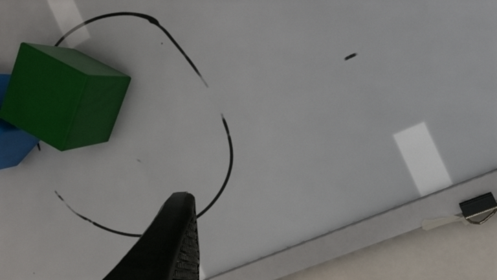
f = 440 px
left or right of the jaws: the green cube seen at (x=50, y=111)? left
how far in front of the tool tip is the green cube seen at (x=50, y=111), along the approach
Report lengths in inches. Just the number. 5.7
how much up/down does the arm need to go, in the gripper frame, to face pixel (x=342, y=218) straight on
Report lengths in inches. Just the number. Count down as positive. +3.6
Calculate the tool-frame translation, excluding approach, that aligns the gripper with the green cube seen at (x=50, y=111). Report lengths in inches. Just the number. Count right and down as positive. (-5.6, +1.2)
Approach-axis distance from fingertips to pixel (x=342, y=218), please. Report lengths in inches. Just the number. 4.7
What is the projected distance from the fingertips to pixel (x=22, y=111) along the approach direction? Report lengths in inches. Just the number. 5.9
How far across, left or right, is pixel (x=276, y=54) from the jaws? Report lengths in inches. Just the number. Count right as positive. -0.5
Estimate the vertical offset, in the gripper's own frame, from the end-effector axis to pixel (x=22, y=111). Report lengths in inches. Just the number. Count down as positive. +1.3
